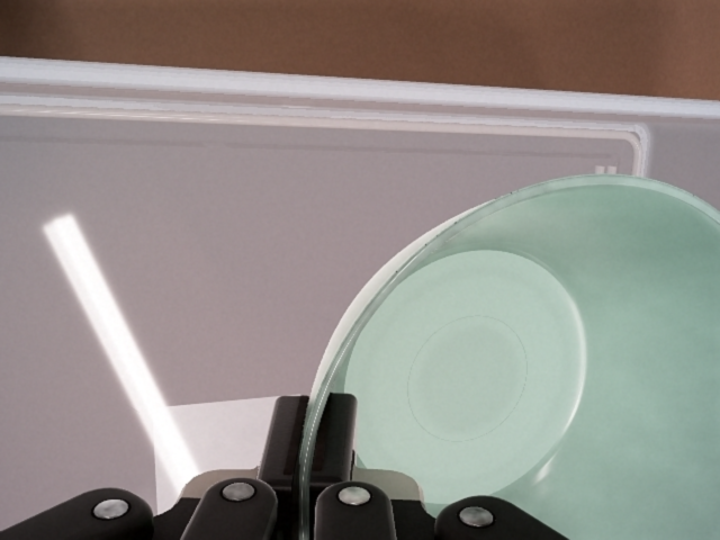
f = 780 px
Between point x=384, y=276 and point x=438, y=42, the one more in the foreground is point x=384, y=276.
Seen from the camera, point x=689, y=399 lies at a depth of 7.9 inches.
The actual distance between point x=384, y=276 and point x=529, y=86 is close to 5.4 inches.
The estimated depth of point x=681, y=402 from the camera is 8.0 inches.
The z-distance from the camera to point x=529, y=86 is 10.2 inches.
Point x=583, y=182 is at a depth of 5.9 inches.
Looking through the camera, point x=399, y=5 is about 9.4 inches away.
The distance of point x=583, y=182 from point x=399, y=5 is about 4.5 inches.
